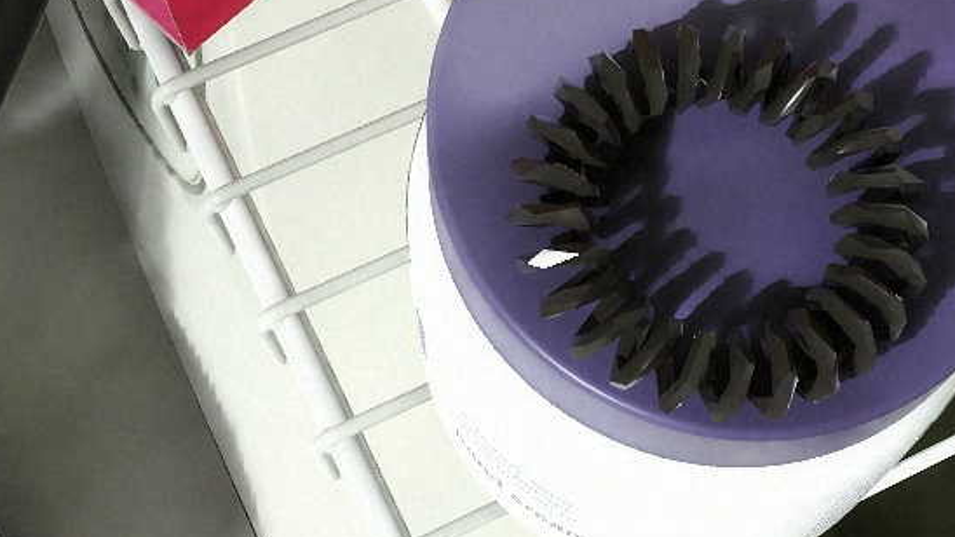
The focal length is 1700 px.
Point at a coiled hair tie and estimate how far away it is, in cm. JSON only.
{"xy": [629, 110], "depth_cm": 21.3}
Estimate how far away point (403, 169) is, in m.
0.548
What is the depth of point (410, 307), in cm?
54.8
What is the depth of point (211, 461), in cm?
61.3
